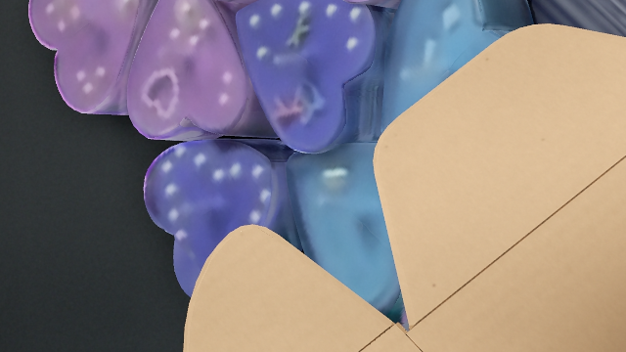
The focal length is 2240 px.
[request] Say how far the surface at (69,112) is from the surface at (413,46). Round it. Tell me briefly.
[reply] The surface at (69,112) and the surface at (413,46) are 5 inches apart.
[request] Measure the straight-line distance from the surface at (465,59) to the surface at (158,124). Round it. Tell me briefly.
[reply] The surface at (158,124) lies at a distance from the surface at (465,59) of about 4 inches.
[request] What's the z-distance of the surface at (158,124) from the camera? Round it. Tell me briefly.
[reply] From the viewpoint of this photo, the surface at (158,124) is 22 inches away.
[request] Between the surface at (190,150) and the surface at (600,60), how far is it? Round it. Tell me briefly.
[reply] Taking depth into account, the surface at (600,60) and the surface at (190,150) are 6 inches apart.
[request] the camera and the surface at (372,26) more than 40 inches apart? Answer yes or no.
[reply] no
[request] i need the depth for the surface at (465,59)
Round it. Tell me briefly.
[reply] The surface at (465,59) lies at roughly 19 inches from the camera.
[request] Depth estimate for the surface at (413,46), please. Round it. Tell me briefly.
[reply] The range from the camera to the surface at (413,46) is 20 inches.
